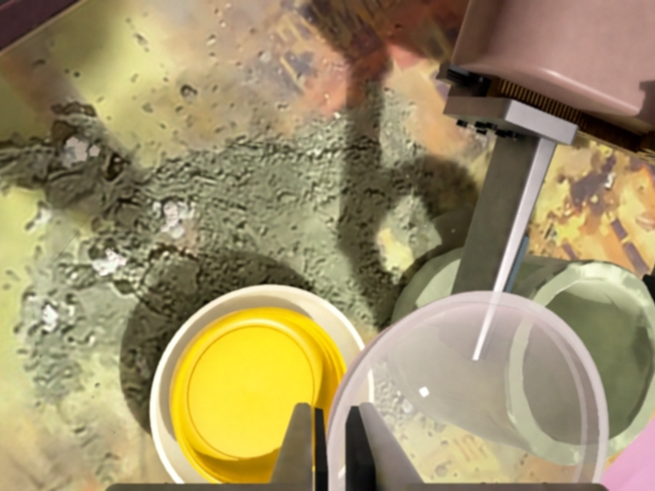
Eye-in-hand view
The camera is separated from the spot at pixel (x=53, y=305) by 0.244 metres.
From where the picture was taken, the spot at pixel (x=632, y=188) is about 0.340 metres away.
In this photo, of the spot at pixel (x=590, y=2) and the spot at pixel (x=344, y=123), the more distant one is the spot at pixel (x=344, y=123).
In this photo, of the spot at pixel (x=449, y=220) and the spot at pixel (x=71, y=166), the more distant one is the spot at pixel (x=449, y=220).
